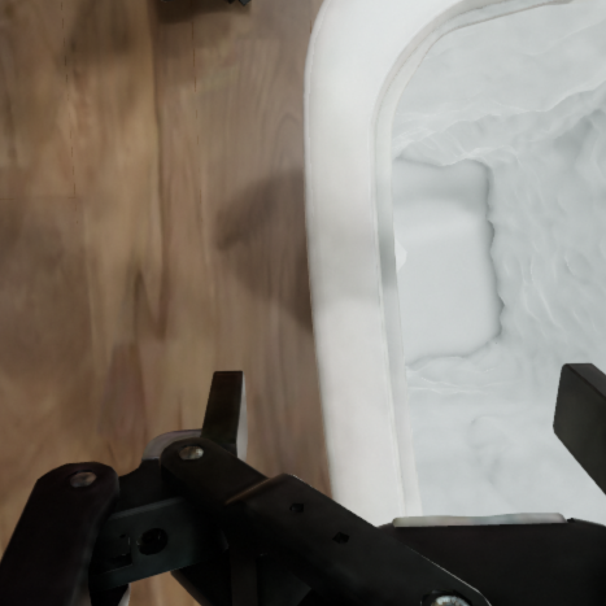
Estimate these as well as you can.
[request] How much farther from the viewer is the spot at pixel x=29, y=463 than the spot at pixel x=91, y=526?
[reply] Around 28.1 in.
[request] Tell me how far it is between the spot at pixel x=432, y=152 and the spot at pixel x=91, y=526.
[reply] Around 27.3 in.
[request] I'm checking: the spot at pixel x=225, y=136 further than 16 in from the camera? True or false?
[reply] True.
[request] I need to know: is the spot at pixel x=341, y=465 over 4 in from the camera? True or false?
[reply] True.
